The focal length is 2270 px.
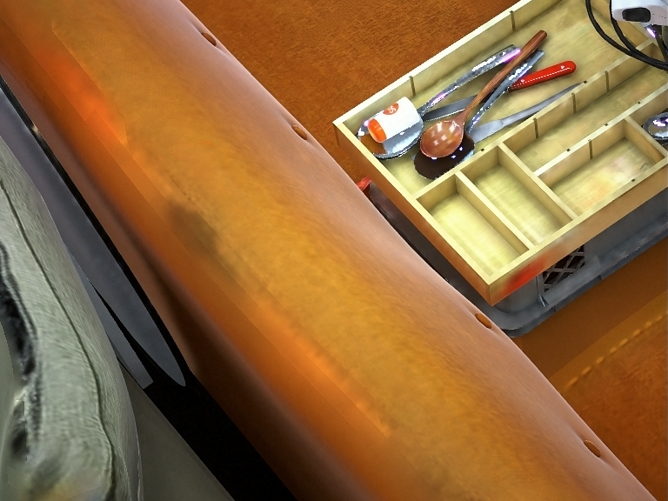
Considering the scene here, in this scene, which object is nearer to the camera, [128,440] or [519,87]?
[128,440]

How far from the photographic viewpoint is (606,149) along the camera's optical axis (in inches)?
103.21

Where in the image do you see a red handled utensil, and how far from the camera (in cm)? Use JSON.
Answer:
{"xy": [526, 83], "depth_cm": 268.2}

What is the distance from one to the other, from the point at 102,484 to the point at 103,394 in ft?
0.346

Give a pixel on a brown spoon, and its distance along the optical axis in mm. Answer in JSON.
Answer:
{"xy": [444, 145], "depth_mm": 2636}

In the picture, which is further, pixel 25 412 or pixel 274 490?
pixel 274 490

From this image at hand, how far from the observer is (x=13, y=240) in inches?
84.32

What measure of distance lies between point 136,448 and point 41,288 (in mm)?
214

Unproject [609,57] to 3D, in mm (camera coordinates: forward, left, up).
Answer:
(2698, -327, 229)

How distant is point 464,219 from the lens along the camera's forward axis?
2592mm

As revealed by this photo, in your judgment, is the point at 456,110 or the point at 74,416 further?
the point at 456,110

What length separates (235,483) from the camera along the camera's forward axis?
9.975 feet

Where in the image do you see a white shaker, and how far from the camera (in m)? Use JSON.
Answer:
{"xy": [400, 115], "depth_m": 2.630}

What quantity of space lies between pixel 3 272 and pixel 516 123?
31.05 inches

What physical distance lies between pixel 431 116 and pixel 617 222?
0.829 feet

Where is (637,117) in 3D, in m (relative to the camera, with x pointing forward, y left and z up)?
(2.617, -0.349, 0.153)

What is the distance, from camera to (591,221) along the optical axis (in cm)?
253.9

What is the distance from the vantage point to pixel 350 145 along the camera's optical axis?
2.648 meters

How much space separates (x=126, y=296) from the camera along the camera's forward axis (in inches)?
108.23

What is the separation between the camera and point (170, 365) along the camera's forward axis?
2.861 meters
